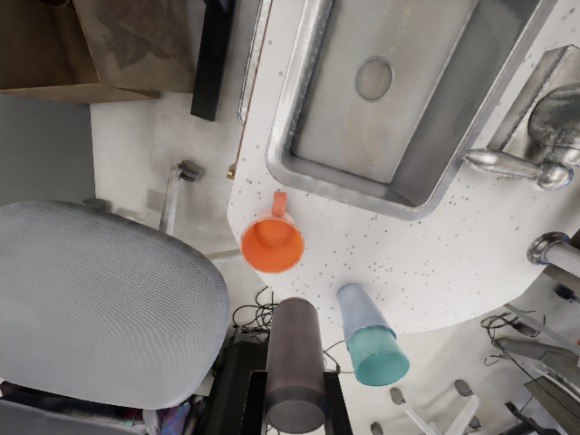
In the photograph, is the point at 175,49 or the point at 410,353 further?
the point at 410,353

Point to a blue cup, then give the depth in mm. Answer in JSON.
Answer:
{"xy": [349, 305], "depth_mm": 235}

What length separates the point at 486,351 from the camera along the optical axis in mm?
1176

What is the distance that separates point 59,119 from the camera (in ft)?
2.23

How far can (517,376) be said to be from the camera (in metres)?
1.27

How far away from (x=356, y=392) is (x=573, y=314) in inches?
45.98

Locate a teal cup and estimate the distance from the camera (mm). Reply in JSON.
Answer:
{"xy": [368, 347], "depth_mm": 186}

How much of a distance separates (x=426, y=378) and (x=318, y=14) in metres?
1.69

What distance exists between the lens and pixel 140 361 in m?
0.42

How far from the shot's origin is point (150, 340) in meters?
0.41

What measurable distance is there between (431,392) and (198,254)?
166.3 centimetres

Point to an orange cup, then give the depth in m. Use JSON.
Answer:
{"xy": [282, 246], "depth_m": 0.235}

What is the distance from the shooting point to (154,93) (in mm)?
646

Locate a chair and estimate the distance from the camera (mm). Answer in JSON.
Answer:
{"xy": [143, 297], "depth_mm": 374}

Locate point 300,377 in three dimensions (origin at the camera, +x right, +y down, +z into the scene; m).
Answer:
(0.004, 0.064, 0.088)

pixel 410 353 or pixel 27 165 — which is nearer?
pixel 27 165

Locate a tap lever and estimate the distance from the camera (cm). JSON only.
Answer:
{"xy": [544, 176], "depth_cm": 17.4}

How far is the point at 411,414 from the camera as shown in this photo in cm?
116.0

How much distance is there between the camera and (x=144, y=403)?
0.48 meters

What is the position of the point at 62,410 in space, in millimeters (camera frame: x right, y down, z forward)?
(-564, 480, 546)

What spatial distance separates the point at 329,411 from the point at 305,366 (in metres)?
0.02

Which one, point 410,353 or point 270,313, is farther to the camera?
point 410,353
